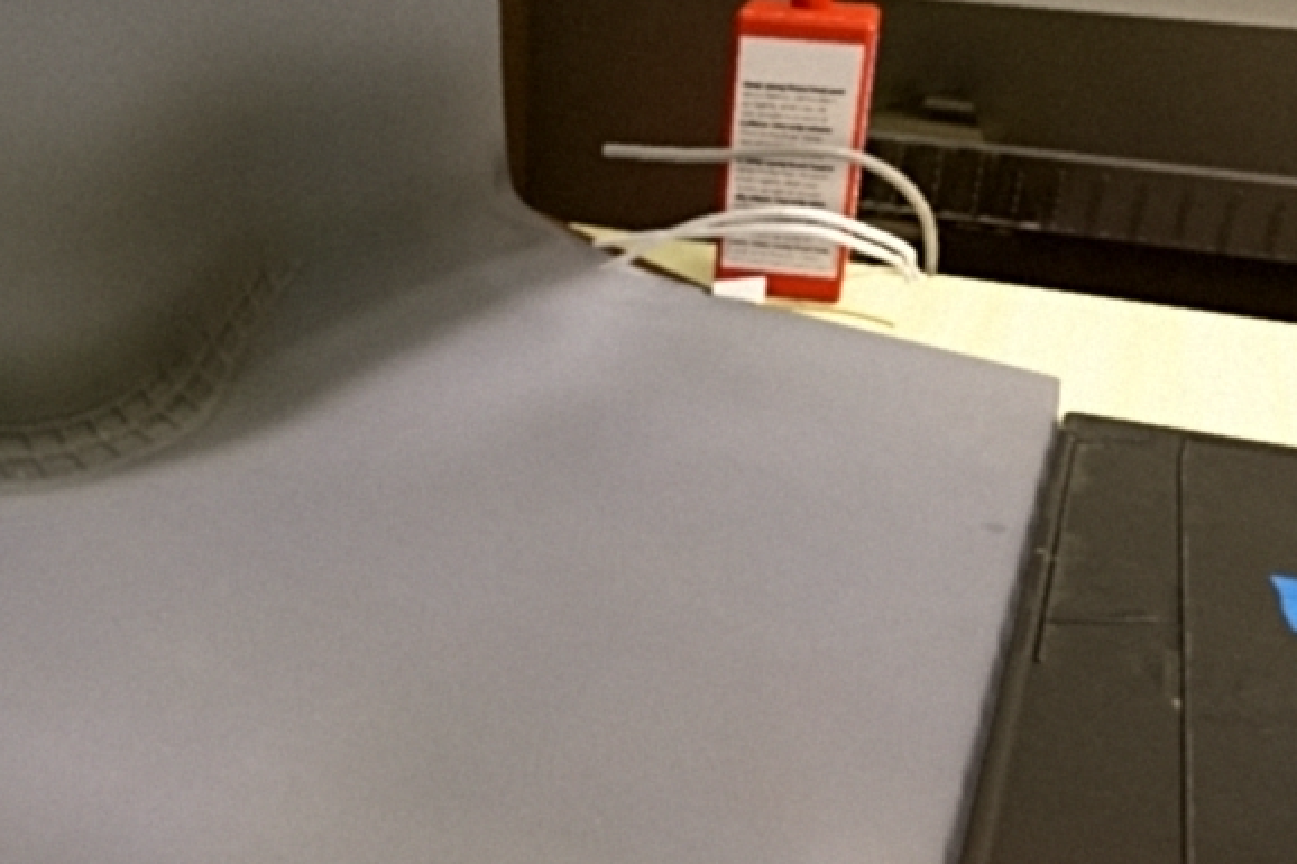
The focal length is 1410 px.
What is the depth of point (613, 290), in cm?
65.9
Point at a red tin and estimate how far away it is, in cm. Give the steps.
Position in the image: (820, 68)
Opposite edges: (733, 32), (874, 44)
Apparent size = √((874 − 733)² + (44 − 32)²) = 142 px
Physical size ≈ 6.1 cm
Distance = focal length × physical size ÷ apparent size = 1410 × 6.1 ÷ 142 = 60.6 cm
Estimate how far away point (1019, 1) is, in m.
0.75
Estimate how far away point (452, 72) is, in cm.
64.5
